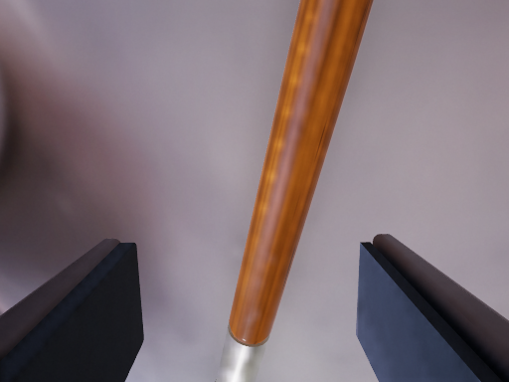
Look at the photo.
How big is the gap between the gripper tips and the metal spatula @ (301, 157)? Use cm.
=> 6 centimeters
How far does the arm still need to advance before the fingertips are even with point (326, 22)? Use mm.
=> 43 millimeters
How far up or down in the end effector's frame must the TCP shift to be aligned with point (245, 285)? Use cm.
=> down 3 centimeters
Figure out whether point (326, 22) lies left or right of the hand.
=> right
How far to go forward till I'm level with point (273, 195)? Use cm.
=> 6 centimeters
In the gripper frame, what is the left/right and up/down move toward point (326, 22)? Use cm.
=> right 2 centimeters, then up 6 centimeters
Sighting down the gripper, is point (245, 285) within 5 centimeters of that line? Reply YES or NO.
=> YES
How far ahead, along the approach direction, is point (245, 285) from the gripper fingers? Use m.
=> 0.07 meters
